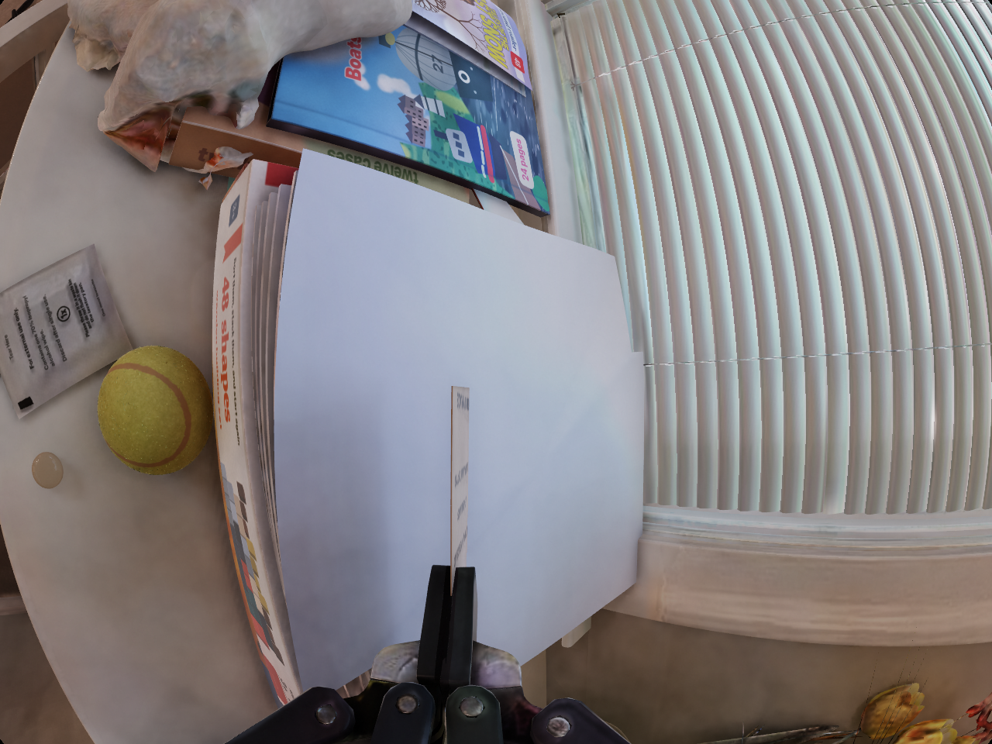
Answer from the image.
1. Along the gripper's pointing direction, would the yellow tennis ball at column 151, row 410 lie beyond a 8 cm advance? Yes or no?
no
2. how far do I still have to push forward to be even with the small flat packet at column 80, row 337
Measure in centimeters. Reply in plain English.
Counting only the direction the gripper points, the small flat packet at column 80, row 337 is ahead of the jaw tips by 6.2 cm.
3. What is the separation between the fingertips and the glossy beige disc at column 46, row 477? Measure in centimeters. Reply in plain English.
The glossy beige disc at column 46, row 477 is located 21.5 cm from the end effector's fingertips.
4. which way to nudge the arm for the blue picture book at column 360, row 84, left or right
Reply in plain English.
To line up with the blue picture book at column 360, row 84, the gripper must shift left.
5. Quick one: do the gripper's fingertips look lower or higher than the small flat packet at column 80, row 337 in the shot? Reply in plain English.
In the shot, the gripper's fingertips appear lower than the small flat packet at column 80, row 337.
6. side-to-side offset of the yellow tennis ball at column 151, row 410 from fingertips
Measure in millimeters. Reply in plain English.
For the fingers to line up with the yellow tennis ball at column 151, row 410, the hand should shift 133 mm left.
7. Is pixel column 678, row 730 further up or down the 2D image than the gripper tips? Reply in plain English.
Pixel column 678, row 730 is further down in the 2D image.
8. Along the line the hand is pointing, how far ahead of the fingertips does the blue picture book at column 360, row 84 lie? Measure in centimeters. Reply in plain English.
Measured along the approach axis, the fingertips are short of the blue picture book at column 360, row 84 by 20.2 cm.
